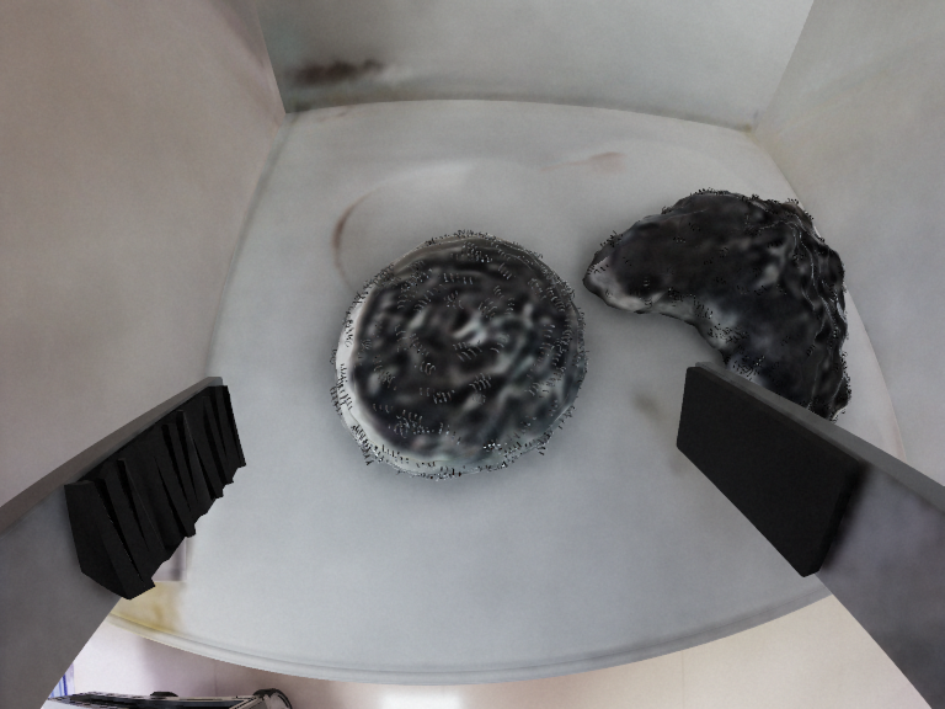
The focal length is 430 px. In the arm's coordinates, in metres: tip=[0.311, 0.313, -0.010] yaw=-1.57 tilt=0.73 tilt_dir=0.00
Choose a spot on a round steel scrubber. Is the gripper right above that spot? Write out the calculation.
Round steel scrubber: at (414, 389)
Spot straight below the gripper: (461, 461)
Gap right in the picture ≈ -0.012 m
Gap up in the picture ≈ 0.019 m
Picture right, in the arm's axes = (cos(yaw), sin(yaw)) = (cos(-1.57), sin(-1.57)) = (0.001, -1.000)
Picture up, in the arm's axes = (-sin(yaw), cos(yaw)) = (1.000, 0.001)
Move = gap right · picture right + gap up · picture up = -0.012 · (0.001, -1.000) + 0.019 · (1.000, 0.001) = (0.019, 0.012) m
Target = tip + move = (0.311, 0.313) + (0.019, 0.012) = (0.330, 0.325) m
Distance to move = √(0.019² + 0.012²) = 0.022 m
Lined up (within 0.02 m)? 0.022 ≥ 0.02, so no
